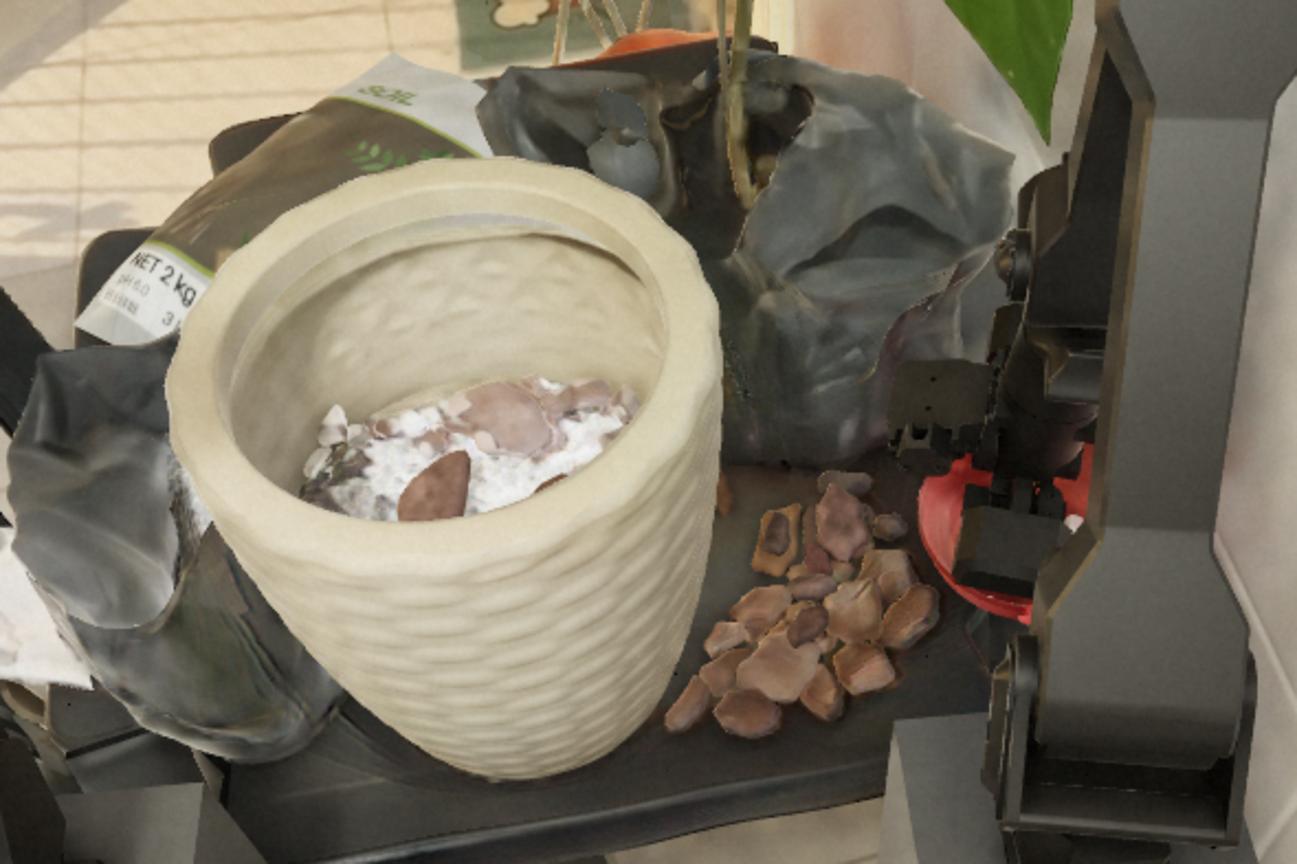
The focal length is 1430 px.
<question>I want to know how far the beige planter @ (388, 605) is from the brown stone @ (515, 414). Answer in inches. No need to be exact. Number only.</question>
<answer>9</answer>
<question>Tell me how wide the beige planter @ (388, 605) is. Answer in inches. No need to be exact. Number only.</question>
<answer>10</answer>
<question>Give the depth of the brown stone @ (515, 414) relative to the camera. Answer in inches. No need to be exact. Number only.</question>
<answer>33</answer>
